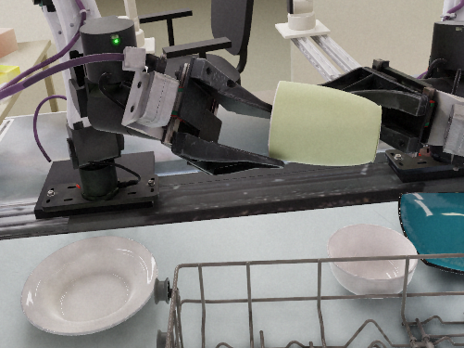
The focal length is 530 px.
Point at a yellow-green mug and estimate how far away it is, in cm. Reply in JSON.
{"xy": [294, 123], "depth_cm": 50.6}
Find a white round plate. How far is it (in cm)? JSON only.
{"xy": [81, 285], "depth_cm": 73.9}
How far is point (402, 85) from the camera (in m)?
0.57
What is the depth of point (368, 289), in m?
0.64
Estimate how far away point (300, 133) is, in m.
0.51
